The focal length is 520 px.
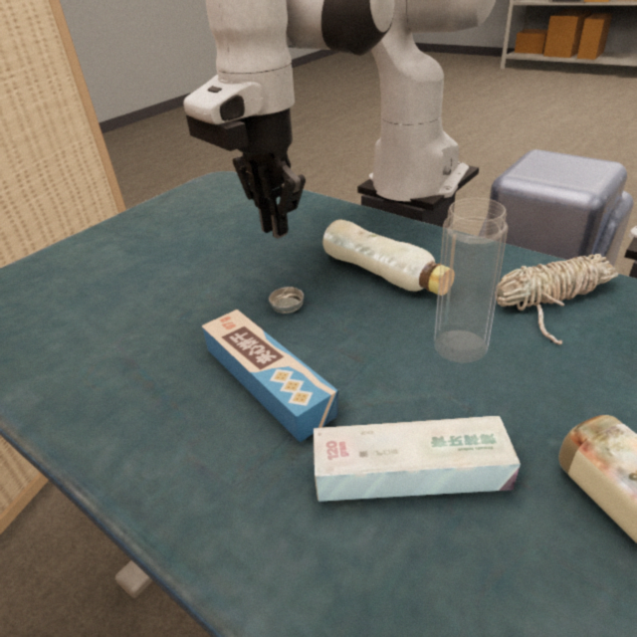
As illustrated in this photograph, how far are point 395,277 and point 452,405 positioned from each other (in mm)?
230

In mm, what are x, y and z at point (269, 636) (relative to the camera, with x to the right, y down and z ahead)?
(-39, 251, 409)

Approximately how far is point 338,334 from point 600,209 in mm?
564

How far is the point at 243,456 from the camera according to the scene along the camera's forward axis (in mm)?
551

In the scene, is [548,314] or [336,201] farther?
[336,201]

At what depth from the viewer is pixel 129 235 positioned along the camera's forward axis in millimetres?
983

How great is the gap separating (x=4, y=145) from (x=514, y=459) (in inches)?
46.38

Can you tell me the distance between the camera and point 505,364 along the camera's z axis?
0.63 m

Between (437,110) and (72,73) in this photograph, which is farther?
(72,73)

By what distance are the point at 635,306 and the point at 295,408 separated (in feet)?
1.63

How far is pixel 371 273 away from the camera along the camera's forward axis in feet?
2.68

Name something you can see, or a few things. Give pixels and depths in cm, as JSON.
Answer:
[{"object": "white toothpaste box", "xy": [370, 458], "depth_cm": 48.8}, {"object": "small silver lid", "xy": [278, 297], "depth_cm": 77.7}, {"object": "clear jar", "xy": [464, 226], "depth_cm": 53.8}, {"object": "white bottle", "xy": [396, 268], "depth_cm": 74.2}]

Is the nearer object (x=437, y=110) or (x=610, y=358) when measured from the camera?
(x=610, y=358)

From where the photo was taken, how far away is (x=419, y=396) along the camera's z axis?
60.1 cm

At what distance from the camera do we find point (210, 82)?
0.61 m

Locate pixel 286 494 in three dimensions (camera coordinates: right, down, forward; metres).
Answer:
(-0.032, 0.173, 0.511)

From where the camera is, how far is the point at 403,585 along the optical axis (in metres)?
0.43

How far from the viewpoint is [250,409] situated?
60.4 cm
